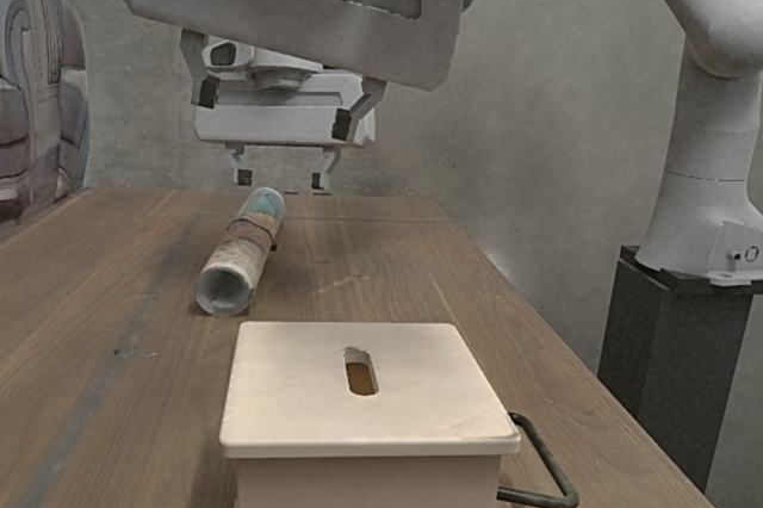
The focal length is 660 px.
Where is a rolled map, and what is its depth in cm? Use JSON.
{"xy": [264, 206], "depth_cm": 103.1}
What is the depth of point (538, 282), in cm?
155.6
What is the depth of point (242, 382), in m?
0.37
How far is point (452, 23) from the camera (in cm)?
39.3
